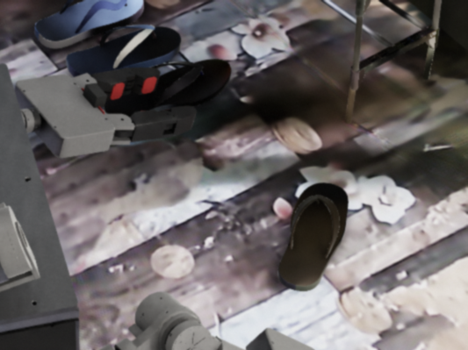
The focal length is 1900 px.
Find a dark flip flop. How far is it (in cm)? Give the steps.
Location: (324, 213)
Edge pixels: (289, 231), (340, 243)
Apparent size = √((340 − 289)² + (243 − 231)²) = 52 px
True size ≈ 9.3 cm
Depth = focal length × true size ÷ apparent size = 1900 × 9.3 ÷ 52 = 339.8 cm
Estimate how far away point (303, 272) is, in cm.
326.2
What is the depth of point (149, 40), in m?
3.64
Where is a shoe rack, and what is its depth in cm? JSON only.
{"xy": [414, 39], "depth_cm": 350.9}
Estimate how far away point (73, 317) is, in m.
2.71
